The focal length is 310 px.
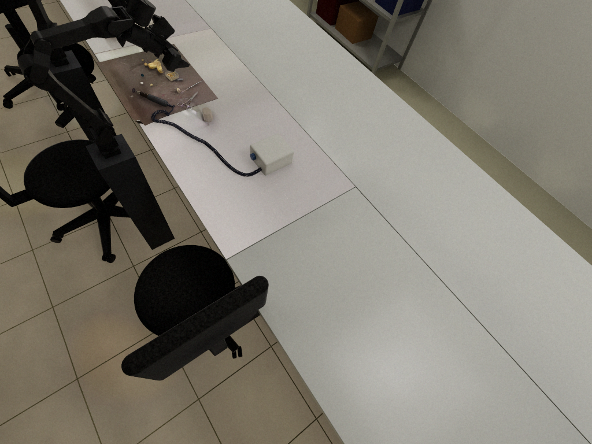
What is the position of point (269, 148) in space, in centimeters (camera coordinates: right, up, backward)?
(-10.7, 29.2, -122.5)

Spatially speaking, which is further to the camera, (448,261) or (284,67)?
(284,67)

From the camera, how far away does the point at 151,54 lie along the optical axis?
60.21 inches

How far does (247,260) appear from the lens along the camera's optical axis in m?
1.06

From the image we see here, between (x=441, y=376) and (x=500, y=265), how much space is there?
0.51 metres

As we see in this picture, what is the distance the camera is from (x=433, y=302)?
107.6 cm

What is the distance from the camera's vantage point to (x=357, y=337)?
985mm

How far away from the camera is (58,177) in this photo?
1.42 m

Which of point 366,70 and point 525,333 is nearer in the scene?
point 525,333

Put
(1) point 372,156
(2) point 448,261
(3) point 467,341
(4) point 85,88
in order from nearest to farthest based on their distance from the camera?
(3) point 467,341, (2) point 448,261, (1) point 372,156, (4) point 85,88

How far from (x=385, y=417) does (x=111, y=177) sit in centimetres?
128.7

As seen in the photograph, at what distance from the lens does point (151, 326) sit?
3.841 ft

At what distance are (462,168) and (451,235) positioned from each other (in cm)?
38.5

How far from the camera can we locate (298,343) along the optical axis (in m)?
0.95

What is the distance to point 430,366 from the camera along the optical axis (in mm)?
969

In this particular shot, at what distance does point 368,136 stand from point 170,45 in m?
0.89

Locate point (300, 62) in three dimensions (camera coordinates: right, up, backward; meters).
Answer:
(0.026, 0.858, -1.655)

